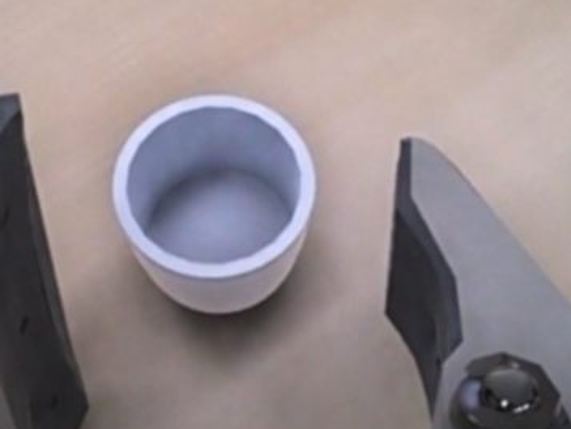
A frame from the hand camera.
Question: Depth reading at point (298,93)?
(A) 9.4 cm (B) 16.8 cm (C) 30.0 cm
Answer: B

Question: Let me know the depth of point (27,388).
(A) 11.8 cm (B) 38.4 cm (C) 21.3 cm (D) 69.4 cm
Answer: A

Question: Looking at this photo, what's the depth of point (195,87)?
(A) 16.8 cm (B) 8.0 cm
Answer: A

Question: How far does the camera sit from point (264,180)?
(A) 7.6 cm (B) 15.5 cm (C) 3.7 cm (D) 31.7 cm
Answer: B

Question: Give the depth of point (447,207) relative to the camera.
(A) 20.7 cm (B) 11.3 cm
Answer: B

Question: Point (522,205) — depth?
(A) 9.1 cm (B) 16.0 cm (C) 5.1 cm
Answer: B

